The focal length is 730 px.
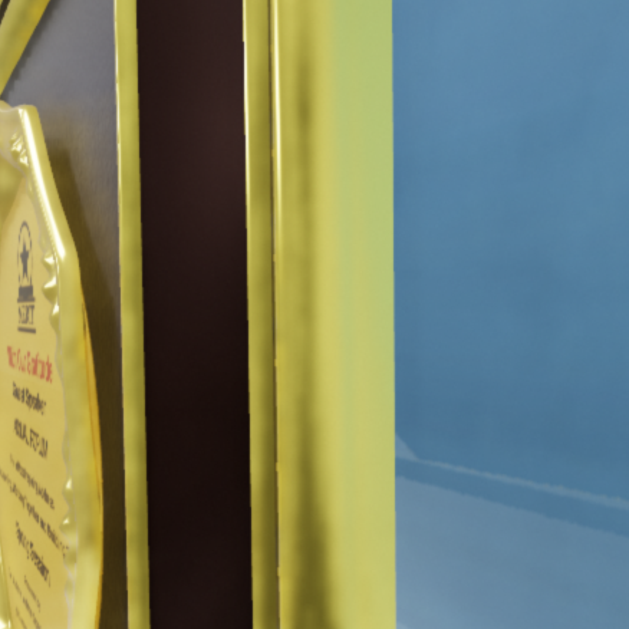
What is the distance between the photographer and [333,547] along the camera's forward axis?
0.209 feet

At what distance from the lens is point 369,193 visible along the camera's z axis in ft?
0.219

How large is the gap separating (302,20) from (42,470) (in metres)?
0.123

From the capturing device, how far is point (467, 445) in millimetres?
166

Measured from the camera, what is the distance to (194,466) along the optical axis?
0.079 metres

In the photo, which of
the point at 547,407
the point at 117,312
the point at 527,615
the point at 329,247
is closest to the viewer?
the point at 329,247

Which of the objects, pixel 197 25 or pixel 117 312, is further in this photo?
pixel 117 312

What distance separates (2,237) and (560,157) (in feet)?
0.474

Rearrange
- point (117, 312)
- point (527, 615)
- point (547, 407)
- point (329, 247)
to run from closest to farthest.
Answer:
point (329, 247)
point (117, 312)
point (547, 407)
point (527, 615)

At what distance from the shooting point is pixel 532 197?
0.128 meters

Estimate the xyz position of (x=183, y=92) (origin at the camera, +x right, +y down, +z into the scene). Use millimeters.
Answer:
(-14, -24, 80)

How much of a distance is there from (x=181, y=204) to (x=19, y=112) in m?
0.068

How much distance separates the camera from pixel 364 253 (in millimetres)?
66

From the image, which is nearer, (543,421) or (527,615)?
(543,421)

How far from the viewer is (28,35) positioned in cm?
15.9

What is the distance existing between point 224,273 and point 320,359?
18mm

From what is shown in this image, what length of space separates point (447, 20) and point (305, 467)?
9.3 cm

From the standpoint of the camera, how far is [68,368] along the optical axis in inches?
4.11

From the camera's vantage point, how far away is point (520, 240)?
0.133 m

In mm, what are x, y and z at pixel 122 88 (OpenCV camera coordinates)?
(-22, -25, 83)

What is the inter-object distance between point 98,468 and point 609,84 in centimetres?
9.7

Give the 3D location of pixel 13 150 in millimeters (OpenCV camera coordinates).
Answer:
(-55, -30, 133)

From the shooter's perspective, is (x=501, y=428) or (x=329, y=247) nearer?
(x=329, y=247)
